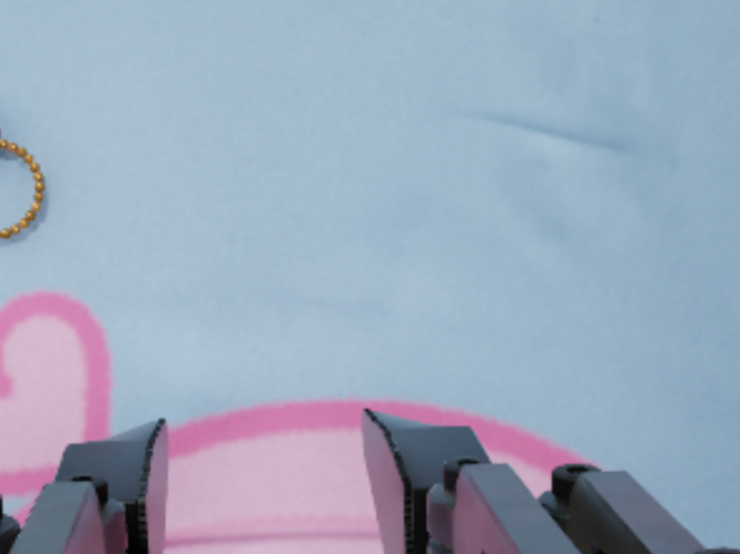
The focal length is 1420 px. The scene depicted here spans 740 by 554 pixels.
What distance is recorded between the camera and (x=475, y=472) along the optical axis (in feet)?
0.536

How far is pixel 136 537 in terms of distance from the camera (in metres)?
0.180

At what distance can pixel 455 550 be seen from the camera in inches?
6.75

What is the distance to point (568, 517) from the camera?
16.8 cm

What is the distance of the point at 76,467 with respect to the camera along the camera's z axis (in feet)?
0.633

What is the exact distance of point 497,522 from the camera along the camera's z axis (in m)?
0.149
